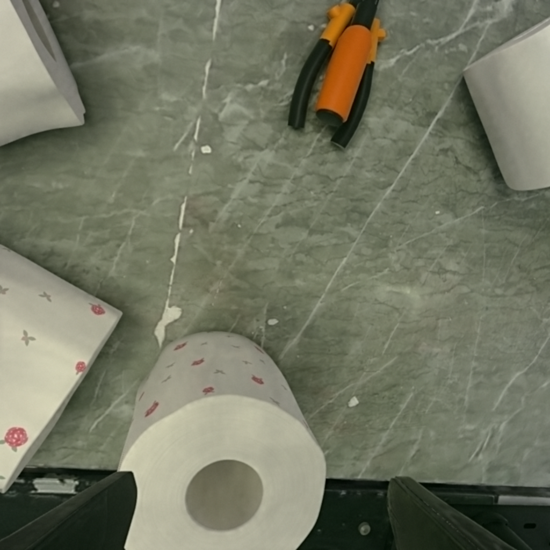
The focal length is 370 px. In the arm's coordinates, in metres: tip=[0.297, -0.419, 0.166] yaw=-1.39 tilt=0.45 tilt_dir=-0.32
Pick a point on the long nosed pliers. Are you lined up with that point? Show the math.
Long nosed pliers: at (312, 66)
Going straight down, the gripper lands at: (213, 304)
Error right in the image: about 0.074 m
Error up in the image: about 0.173 m
Image right, in the arm's axes = (cos(yaw), sin(yaw)) = (cos(-1.39), sin(-1.39)) = (0.180, -0.984)
Image up, in the arm's axes = (-sin(yaw), cos(yaw)) = (0.984, 0.180)
Move = error right * image right + error up * image up = 0.074 * (0.180, -0.984) + 0.173 * (0.984, 0.180) = (0.184, -0.042) m
New position = tip + move = (0.297, -0.419) + (0.184, -0.042) = (0.481, -0.461) m
Length of the move = sqrt(0.184^2 + (-0.042)^2) = 0.189 m
Lined up (within 0.02 m)? 0.189 >= 0.02, so no
